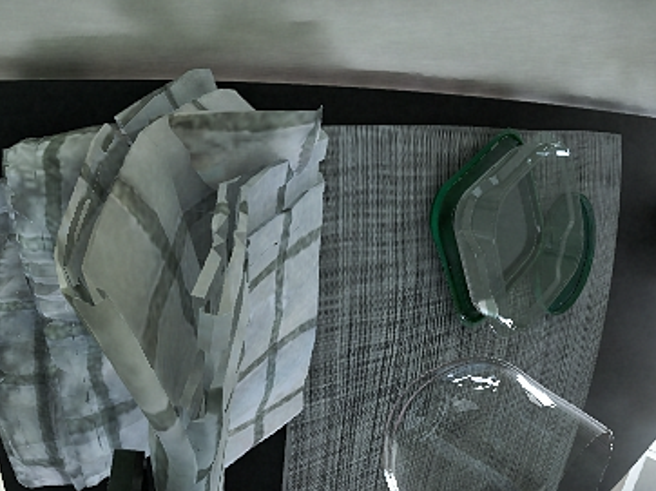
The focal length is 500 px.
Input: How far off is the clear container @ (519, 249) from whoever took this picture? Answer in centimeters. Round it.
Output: 29
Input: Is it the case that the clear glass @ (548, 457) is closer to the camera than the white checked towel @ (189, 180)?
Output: no
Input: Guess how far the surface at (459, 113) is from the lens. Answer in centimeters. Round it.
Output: 26
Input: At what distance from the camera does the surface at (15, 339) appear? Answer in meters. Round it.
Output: 0.13
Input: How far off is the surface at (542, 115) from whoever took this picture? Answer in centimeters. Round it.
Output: 30
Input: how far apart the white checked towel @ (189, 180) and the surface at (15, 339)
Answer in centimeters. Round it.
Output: 8
